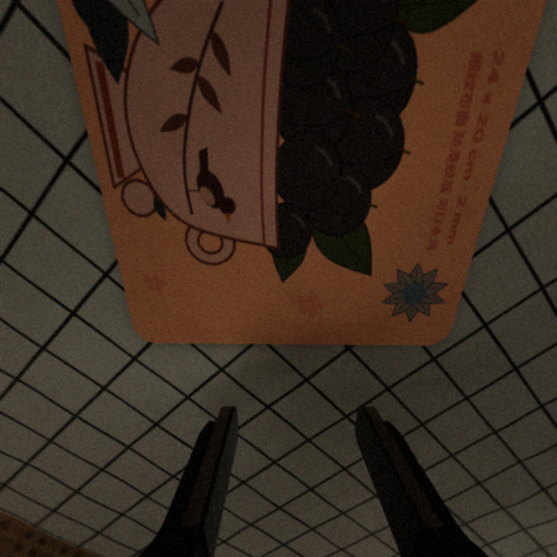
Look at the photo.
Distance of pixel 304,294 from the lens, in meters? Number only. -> 0.104
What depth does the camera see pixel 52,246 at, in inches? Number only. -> 3.9
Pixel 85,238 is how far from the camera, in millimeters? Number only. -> 99
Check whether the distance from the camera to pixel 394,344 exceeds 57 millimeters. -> yes
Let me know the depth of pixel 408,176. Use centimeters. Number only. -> 8.8
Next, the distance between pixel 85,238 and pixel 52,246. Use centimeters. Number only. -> 2.1
